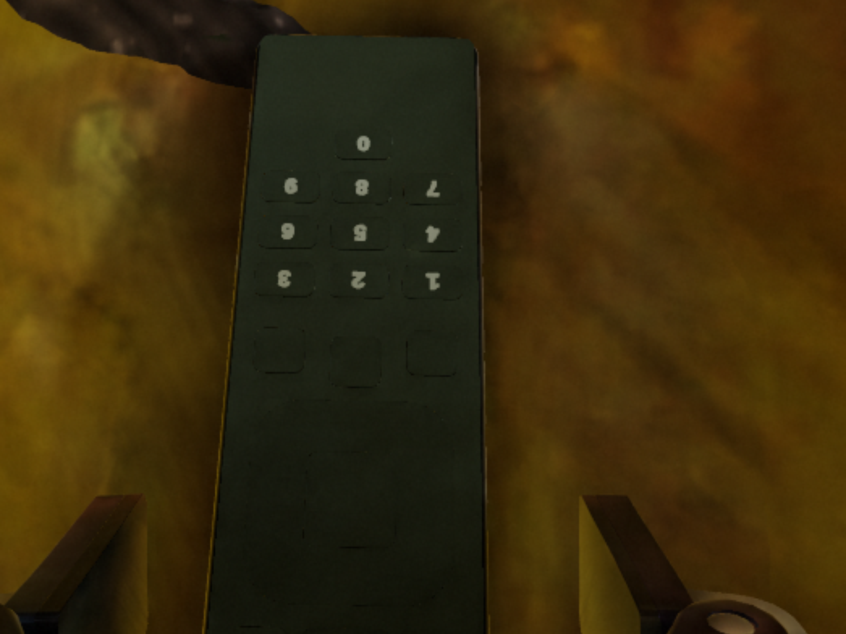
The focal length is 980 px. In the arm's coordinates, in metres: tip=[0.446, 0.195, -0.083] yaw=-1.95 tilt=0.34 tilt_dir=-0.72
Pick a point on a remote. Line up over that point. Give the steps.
Remote: at (382, 455)
Spot straight below the gripper: (361, 539)
Error right in the image ≈ 0.003 m
Error up in the image ≈ 0.013 m
Image right, in the arm's axes = (cos(yaw), sin(yaw)) = (cos(-1.95), sin(-1.95)) = (-0.370, -0.929)
Image up, in the arm's axes = (-sin(yaw), cos(yaw)) = (0.929, -0.370)
Move = error right × image right + error up × image up = 0.003 × (-0.370, -0.929) + 0.013 × (0.929, -0.370) = (0.011, -0.008) m
Target = tip + move = (0.446, 0.195) + (0.011, -0.008) = (0.457, 0.187) m
Distance to move = √(0.011² + (-0.008)²) = 0.014 m
Lined up to begin with (within 0.02 m)? 0.014 < 0.02, so yes
